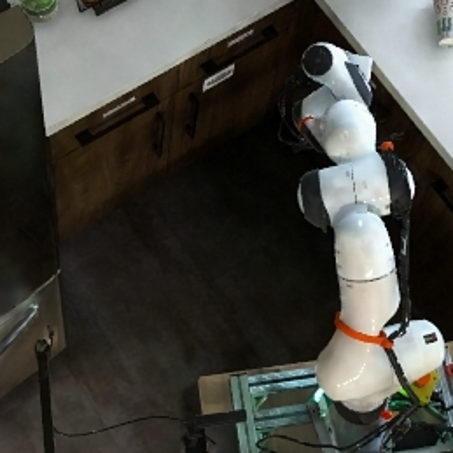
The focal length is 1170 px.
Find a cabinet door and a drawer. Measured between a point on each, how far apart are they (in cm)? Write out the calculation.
Cabinet door: at (202, 116), depth ≈ 319.1 cm
Drawer: at (264, 25), depth ≈ 294.3 cm
Difference across the image ≈ 29.0 cm
Depth difference = 319.1 - 294.3 = 24.8 cm
Total distance = √(difference across the image² + depth difference²) = √(29.0² + 24.8²) = 38.2 cm
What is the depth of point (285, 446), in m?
2.510
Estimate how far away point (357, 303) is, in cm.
215.5
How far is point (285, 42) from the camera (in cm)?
313.7
